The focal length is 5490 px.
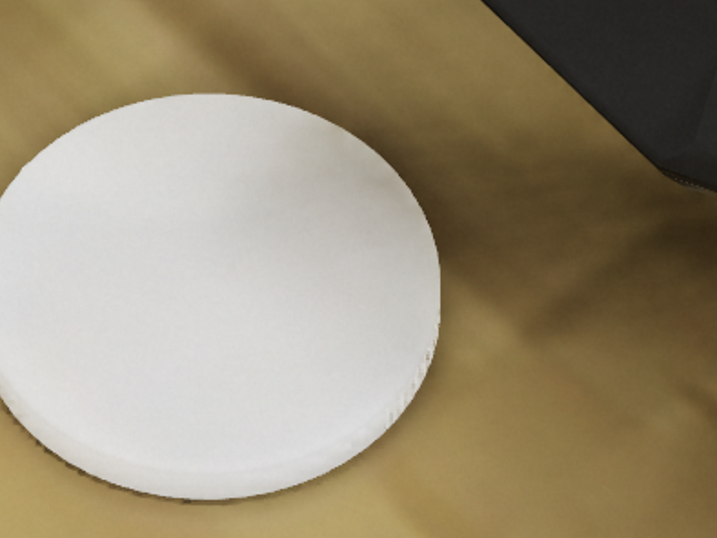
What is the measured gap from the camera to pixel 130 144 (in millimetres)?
654

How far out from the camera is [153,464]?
0.627m

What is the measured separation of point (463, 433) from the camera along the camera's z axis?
63.8cm

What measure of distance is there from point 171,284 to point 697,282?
6.3cm

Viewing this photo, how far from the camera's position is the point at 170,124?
2.150 feet

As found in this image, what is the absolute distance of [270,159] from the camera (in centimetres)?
65.3

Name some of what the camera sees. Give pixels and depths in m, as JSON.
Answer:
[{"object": "white lid", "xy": [290, 338], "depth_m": 0.638}]

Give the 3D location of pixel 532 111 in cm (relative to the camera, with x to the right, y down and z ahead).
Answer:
(2.1, -1.9, 66.6)

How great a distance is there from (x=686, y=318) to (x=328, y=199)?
0.045 metres

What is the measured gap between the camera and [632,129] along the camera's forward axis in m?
0.564

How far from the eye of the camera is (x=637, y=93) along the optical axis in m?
0.563

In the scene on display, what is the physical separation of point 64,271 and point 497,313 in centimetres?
5.1

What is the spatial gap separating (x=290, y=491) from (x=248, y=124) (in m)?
0.049

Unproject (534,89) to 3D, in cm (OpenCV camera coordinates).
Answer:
(2.1, -2.2, 66.8)

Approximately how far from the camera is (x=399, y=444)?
63.7 cm
